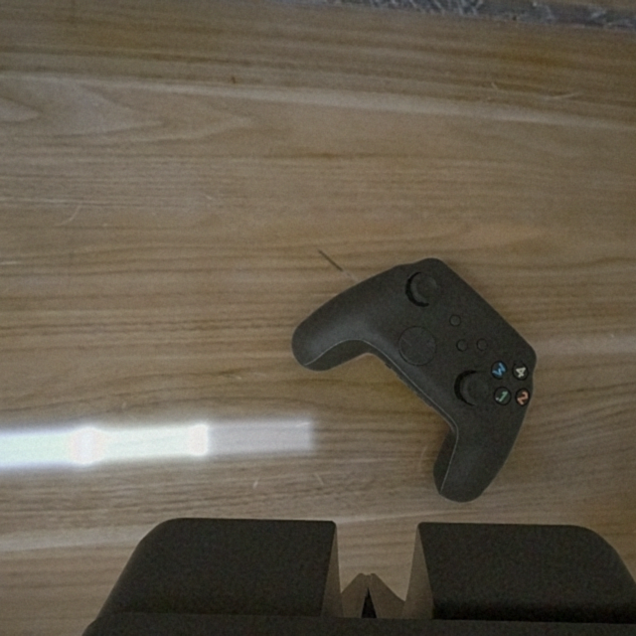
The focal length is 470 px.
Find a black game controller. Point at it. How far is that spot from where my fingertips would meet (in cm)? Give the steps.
Where the fingertips would meet: at (365, 585), depth ≈ 14.7 cm
Black game controller: at (477, 382), depth ≈ 26.9 cm
Ahead = object depth - fingertip depth = 26.9 - 14.7 = 12.2 cm
Right of the fingertips ≈ 6.5 cm
Down from the fingertips ≈ -4.7 cm
Total distance = √(ahead² + right² + down²) = √(12.2² + 6.5² + (-4.7)²) = 14.6 cm
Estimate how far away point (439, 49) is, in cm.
34.8
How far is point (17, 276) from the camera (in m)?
0.281
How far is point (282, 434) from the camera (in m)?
0.300
